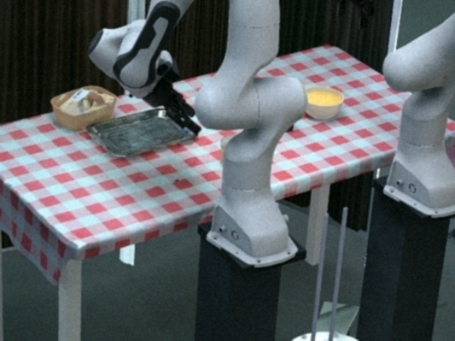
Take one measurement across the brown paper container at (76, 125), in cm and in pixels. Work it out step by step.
True size ≈ 17.4 cm
Opposite edges: (54, 118), (117, 97)
Size in the image = √((117 − 54)² + (118 − 97)²) = 66 px
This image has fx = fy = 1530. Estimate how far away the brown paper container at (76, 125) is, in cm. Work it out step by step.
Depth = focal length × true size / size in the image = 1530 × 17.4 / 66 = 403.4 cm
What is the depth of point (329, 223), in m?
4.81
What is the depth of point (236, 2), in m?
3.26
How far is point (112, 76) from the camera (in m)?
3.64
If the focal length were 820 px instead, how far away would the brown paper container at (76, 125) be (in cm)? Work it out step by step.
Depth = focal length × true size / size in the image = 820 × 17.4 / 66 = 216.2 cm
